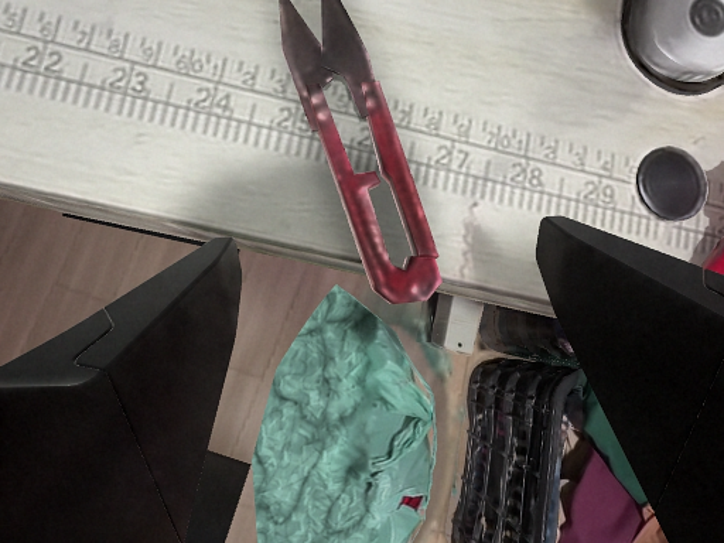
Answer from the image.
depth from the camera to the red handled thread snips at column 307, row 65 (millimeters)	156
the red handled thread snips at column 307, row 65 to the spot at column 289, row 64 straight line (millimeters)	6
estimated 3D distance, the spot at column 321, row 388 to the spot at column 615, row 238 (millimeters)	509
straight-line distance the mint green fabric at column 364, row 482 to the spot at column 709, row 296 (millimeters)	612
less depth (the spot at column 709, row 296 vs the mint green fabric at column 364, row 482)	spot at column 709, row 296
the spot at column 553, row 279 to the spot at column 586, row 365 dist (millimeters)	18
